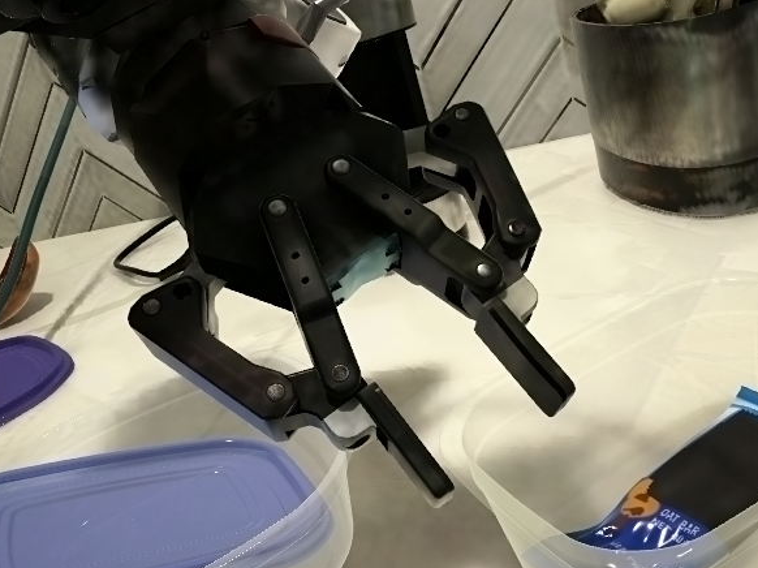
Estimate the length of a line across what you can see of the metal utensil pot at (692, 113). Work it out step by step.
True size ~ 13.4 cm
Edge pixels: (676, 19), (713, 216)
Size in the image = sqrt((713 - 676)**2 + (216 - 19)**2) = 200 px
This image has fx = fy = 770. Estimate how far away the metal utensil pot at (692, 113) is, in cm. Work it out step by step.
Depth = focal length * true size / size in the image = 770 * 13.4 / 200 = 51.6 cm
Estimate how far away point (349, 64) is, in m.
0.659
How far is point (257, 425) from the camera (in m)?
0.233
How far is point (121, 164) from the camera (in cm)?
95.4
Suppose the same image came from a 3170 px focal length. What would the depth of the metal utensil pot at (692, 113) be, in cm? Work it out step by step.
Depth = focal length * true size / size in the image = 3170 * 13.4 / 200 = 212.4 cm
